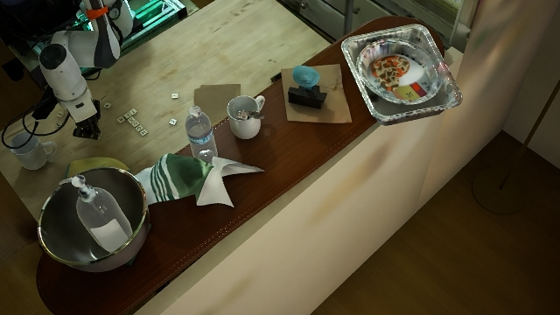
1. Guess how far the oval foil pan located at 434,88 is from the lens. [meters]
1.7
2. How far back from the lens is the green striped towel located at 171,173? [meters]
1.5
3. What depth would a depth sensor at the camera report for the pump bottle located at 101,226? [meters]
1.4
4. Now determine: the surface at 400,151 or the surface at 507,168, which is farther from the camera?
surface at 507,168
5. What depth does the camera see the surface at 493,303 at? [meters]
2.5
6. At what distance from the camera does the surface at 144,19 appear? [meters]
2.2
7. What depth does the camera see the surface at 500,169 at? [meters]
2.8
